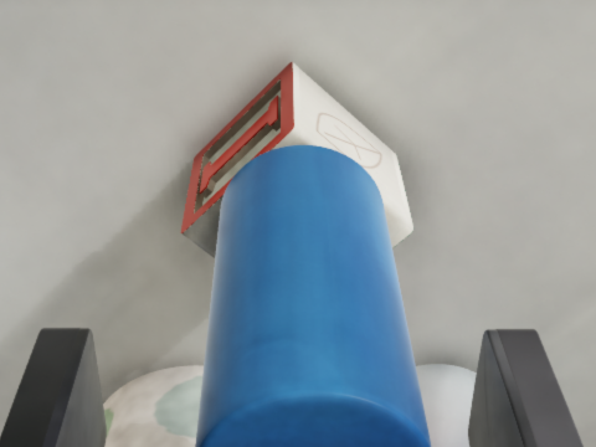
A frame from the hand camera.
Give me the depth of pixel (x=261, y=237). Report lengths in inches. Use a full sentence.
Seen from the camera, pixel (x=261, y=237) lies at a depth of 4.9in.
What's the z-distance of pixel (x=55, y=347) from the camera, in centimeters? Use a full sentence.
The camera sees pixel (x=55, y=347) at a depth of 11.2cm.
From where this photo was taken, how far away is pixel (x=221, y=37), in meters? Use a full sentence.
Pixel (x=221, y=37) appears at a camera distance of 0.168m.
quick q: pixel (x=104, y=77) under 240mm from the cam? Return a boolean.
true
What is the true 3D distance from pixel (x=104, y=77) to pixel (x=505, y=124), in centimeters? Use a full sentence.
Pixel (x=104, y=77) and pixel (x=505, y=124) sit about 8.2cm from each other.
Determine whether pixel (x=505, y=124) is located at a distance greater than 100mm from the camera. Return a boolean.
true
